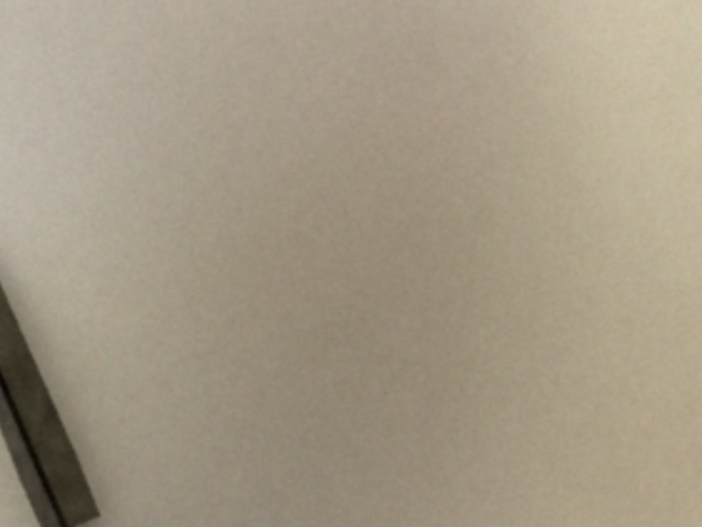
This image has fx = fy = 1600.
the surface at column 18, row 460 camera distance	353 mm.
camera depth of the surface at column 46, row 500	349 mm.
Euclidean distance the surface at column 43, row 418 to the surface at column 46, row 500	18 mm.
3D distance between the surface at column 51, row 398 and the surface at column 58, row 510	24 mm.
the surface at column 58, row 510 camera range	353 mm.
